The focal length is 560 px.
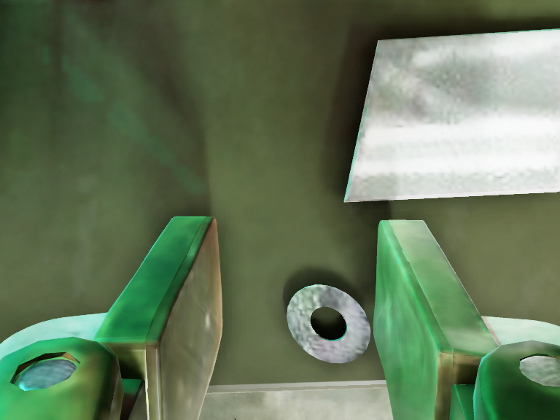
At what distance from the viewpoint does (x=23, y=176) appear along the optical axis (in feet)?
0.346

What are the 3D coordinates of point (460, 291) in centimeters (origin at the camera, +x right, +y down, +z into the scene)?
(2.2, 1.0, 6.7)

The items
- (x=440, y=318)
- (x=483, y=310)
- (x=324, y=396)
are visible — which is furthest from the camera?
(x=324, y=396)

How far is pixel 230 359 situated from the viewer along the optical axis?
3.98 inches

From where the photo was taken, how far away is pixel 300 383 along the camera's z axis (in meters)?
0.100

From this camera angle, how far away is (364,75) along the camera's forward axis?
0.104 m

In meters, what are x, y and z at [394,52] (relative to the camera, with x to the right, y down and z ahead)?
(0.021, -0.028, 0.100)

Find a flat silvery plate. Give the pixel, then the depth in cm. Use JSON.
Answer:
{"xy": [426, 133], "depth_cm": 9.9}

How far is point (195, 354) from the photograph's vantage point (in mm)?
76

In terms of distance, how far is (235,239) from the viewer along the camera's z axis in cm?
10.3

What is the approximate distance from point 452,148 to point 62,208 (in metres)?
0.071

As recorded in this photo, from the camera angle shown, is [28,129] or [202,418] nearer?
[28,129]

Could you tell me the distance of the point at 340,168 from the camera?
10.3cm

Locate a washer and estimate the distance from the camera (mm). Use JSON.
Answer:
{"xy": [357, 341], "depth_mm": 98}

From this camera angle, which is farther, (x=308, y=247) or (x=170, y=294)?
(x=308, y=247)

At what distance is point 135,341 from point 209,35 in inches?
2.64

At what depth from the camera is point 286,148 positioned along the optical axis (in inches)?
4.07

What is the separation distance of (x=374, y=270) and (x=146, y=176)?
4.5 cm
